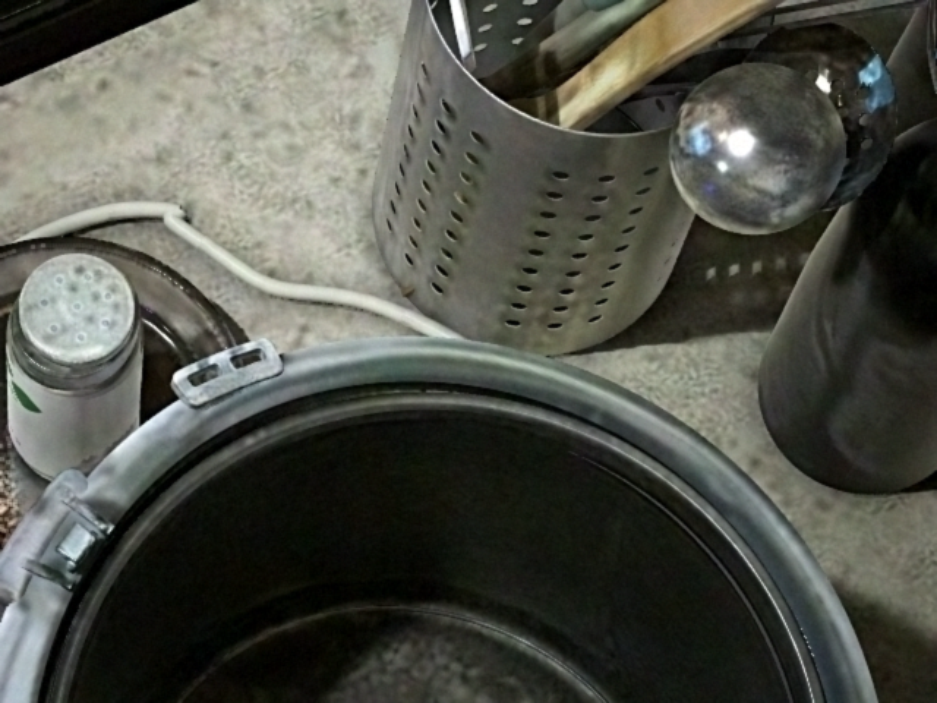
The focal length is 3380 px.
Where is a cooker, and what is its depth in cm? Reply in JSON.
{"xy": [290, 378], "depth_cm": 101.7}
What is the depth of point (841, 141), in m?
1.082
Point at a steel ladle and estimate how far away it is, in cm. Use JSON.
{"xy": [779, 139], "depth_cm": 106.9}
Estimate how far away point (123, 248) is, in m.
1.236
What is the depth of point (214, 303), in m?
1.260
